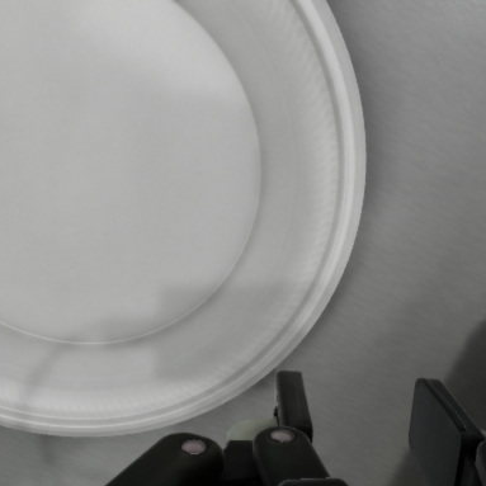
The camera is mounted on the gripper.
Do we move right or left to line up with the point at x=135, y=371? The answer is left.
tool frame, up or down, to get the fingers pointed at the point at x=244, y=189 Move up.
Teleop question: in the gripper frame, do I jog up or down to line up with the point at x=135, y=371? Move down.
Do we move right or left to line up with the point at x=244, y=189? The answer is left.
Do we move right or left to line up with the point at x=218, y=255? The answer is left.
